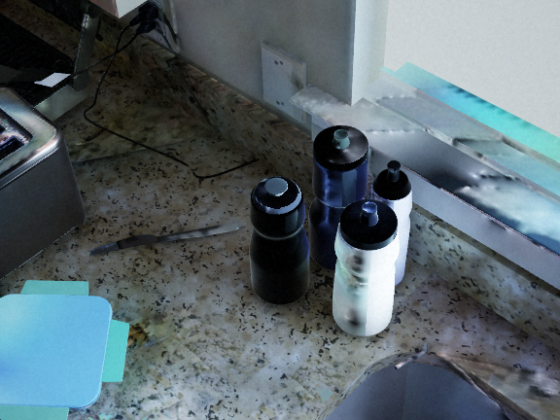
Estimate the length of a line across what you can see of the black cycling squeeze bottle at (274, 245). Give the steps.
Real size ≈ 8.4 cm
Opposite edges: (248, 245), (308, 245)
Size in pixels = 308 − 248 = 60 px
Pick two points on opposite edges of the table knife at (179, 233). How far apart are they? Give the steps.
Real size ≈ 23.3 cm
Opposite edges: (92, 249), (237, 224)
Size in pixels = √((237 − 92)² + (249 − 224)²) = 147 px
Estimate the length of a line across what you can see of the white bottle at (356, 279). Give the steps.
Real size ≈ 8.0 cm
Opposite edges: (334, 278), (394, 283)
Size in pixels = √((394 − 334)² + (283 − 278)²) = 60 px
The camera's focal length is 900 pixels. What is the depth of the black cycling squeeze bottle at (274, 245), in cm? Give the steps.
Distance = focal length × real size / size in pixels = 900 × 8.4 / 60 = 126.0 cm
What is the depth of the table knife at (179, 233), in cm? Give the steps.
Distance = focal length × real size / size in pixels = 900 × 23.3 / 147 = 142.7 cm
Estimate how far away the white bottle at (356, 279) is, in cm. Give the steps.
Distance = focal length × real size / size in pixels = 900 × 8.0 / 60 = 120.0 cm
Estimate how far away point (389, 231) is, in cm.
112.5
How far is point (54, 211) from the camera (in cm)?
138.0
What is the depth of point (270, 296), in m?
1.305
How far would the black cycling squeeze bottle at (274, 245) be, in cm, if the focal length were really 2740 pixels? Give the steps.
Distance = focal length × real size / size in pixels = 2740 × 8.4 / 60 = 383.6 cm
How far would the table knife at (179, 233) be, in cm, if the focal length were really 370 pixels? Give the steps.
Distance = focal length × real size / size in pixels = 370 × 23.3 / 147 = 58.6 cm
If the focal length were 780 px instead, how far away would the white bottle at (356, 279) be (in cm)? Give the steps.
Distance = focal length × real size / size in pixels = 780 × 8.0 / 60 = 104.0 cm
